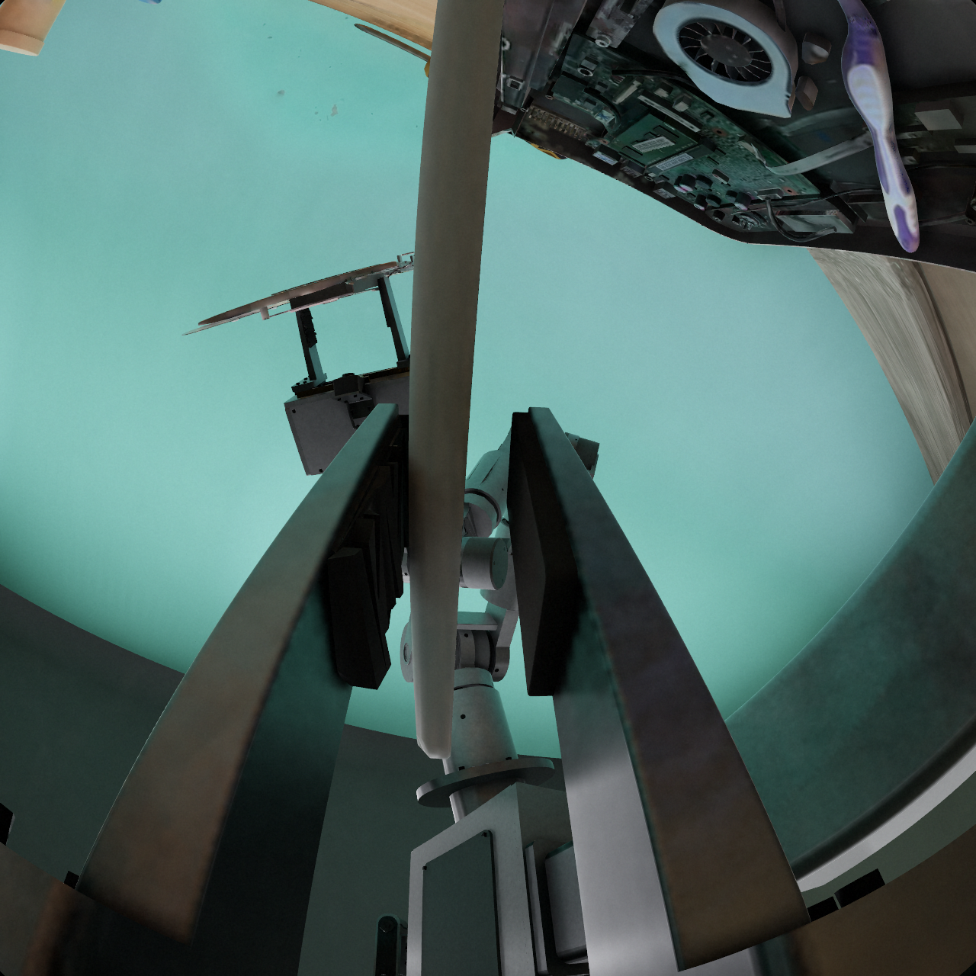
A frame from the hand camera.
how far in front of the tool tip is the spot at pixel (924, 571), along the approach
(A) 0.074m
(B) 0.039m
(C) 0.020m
A
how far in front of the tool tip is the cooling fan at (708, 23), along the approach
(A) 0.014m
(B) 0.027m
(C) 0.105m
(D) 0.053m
D
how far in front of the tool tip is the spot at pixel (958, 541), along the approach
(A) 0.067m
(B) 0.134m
A
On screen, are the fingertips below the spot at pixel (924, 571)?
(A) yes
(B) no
B
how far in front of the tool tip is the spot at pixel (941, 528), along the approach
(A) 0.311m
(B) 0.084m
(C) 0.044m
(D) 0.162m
B
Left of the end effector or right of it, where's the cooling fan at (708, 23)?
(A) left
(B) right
B
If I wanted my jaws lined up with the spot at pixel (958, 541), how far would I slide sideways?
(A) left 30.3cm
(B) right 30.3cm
B
